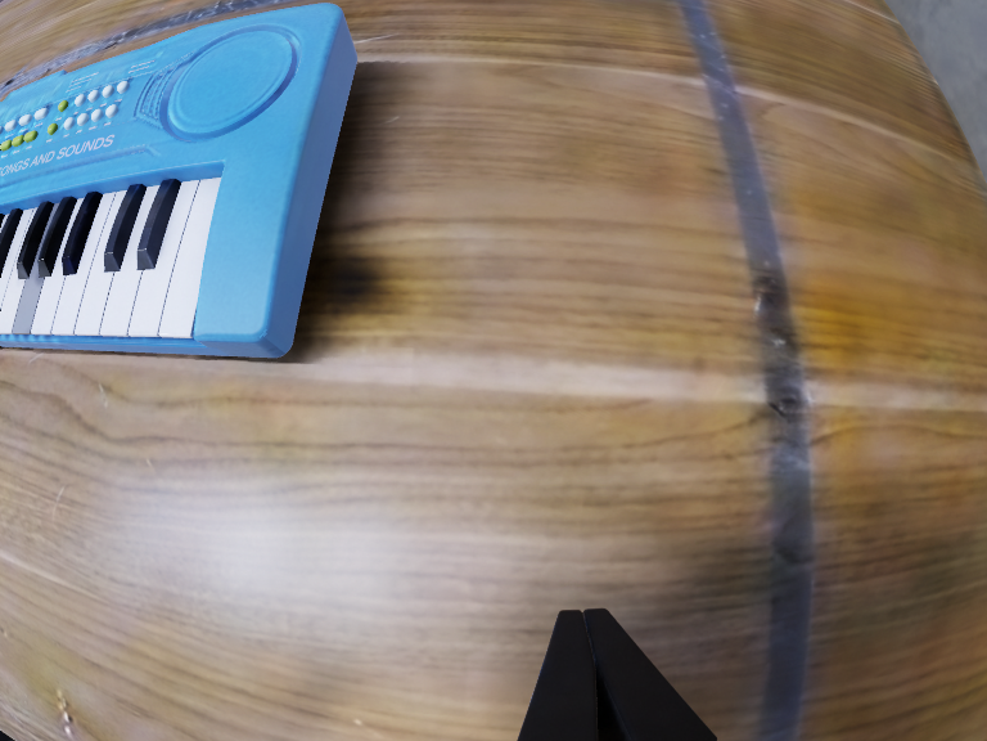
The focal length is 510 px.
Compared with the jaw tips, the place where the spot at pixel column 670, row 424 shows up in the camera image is higher.
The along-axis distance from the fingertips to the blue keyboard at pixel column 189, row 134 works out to 132 mm.
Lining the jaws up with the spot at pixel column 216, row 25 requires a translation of 149 mm to the left and 162 mm up.
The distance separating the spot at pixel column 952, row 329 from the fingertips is 264 mm.
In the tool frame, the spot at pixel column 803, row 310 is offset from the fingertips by 122 mm to the right, 26 mm up and 131 mm forward.
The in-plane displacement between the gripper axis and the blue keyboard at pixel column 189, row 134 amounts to 140 mm to the left and 102 mm up.
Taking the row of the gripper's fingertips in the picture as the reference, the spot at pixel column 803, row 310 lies above it.
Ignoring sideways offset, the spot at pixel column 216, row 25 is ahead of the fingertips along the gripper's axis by 170 mm.
